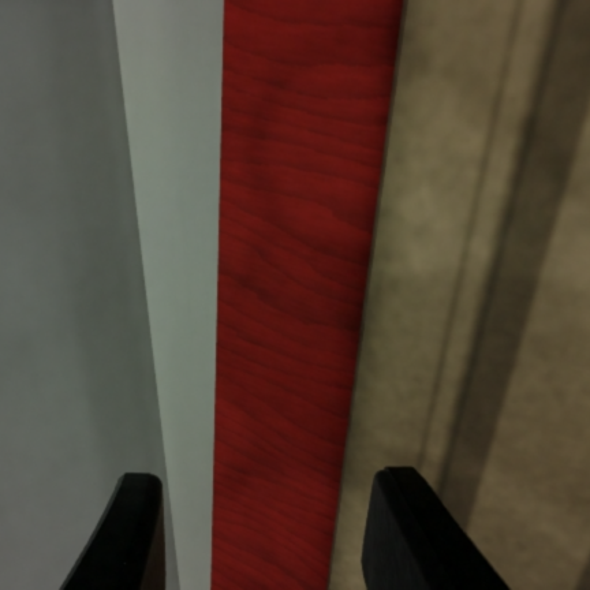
Query: What's the approach-axis offset to the spot at (465, 135) from the fingertips? Answer in cm.
Result: approximately 1.3 cm
Query: Is the gripper currently to the right of the spot at (465, 135), so that it must move left?
Result: no
Query: Robot, how far up or down in your own frame do you need to shift to line up with the spot at (465, 135)? Answer in cm.
Result: 6.0 cm up
